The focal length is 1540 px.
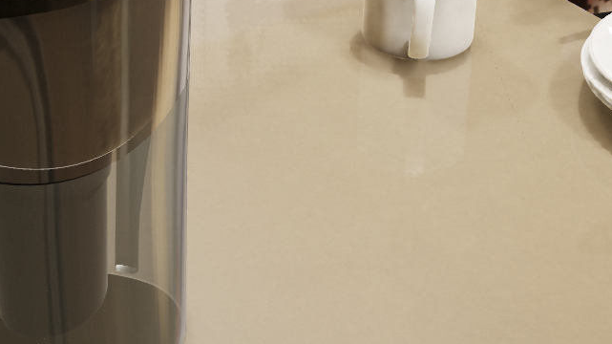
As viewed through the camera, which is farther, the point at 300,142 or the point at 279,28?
the point at 279,28

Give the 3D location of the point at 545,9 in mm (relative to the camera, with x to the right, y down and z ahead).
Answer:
(184, -125, 1187)

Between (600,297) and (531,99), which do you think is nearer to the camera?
(600,297)

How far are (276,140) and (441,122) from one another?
0.373 ft

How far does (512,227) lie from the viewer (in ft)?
3.051

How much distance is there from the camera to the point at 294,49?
1.123 metres

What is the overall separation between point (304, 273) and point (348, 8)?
0.350m

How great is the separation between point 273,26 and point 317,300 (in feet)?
1.123

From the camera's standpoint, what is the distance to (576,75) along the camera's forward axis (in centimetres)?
109.7

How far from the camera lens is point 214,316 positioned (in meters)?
0.850

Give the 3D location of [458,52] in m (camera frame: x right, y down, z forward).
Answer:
(0.111, -0.087, 1.117)

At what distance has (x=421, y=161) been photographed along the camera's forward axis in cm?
99.4

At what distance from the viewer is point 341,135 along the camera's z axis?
1019mm

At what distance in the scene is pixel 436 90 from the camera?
3.524 feet

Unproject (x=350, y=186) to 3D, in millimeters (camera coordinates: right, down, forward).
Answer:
(28, 9, 966)

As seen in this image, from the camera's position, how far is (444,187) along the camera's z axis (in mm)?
967

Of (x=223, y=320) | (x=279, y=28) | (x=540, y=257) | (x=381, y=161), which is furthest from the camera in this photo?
(x=279, y=28)

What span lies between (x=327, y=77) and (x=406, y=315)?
0.277 metres

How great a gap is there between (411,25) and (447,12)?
50mm

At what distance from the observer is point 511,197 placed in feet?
3.146

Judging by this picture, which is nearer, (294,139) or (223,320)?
(223,320)

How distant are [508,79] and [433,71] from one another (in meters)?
0.053

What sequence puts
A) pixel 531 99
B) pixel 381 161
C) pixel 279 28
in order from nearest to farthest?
1. pixel 381 161
2. pixel 531 99
3. pixel 279 28
